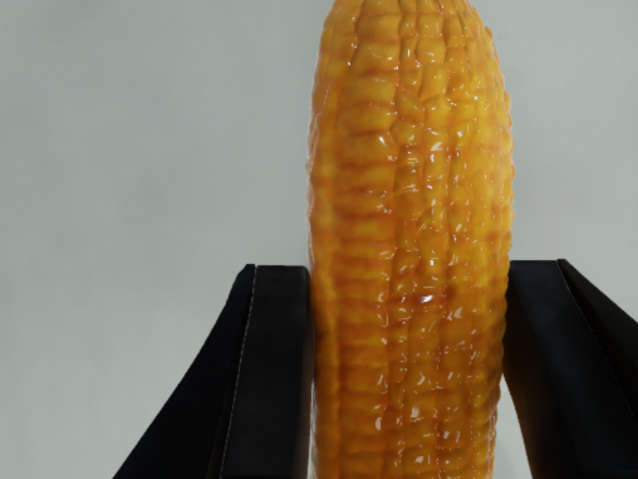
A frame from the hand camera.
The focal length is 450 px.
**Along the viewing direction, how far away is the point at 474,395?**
About 0.077 m.

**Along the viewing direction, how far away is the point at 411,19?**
About 0.070 m.

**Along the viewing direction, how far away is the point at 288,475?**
About 0.059 m.

